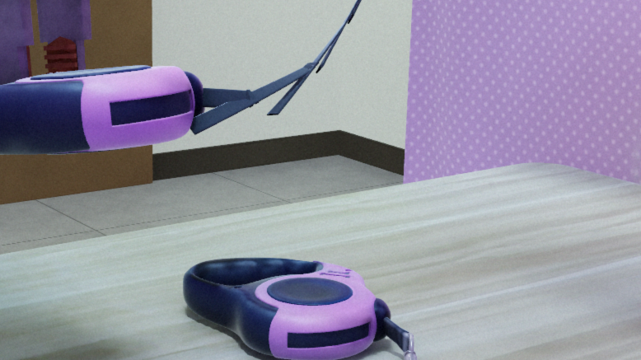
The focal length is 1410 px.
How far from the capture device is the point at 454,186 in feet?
3.80

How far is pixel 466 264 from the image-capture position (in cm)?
95.0

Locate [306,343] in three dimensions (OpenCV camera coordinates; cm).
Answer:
(-0.7, 8.7, 75.4)

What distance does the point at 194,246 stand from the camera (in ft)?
3.19

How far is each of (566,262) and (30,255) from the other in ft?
1.19

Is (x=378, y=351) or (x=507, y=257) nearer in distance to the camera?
(x=378, y=351)

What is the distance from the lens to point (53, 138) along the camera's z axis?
52.7 centimetres

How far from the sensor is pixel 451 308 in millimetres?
860

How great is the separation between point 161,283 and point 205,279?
2.32 inches

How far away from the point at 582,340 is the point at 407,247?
200mm

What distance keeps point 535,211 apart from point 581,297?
208 mm

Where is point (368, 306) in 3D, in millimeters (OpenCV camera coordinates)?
(26, 69, 775)

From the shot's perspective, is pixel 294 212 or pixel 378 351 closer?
pixel 378 351

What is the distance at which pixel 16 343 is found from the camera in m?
0.78

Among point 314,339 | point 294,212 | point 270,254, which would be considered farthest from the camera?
point 294,212

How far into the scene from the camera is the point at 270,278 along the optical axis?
2.676 ft

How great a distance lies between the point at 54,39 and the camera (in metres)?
0.63
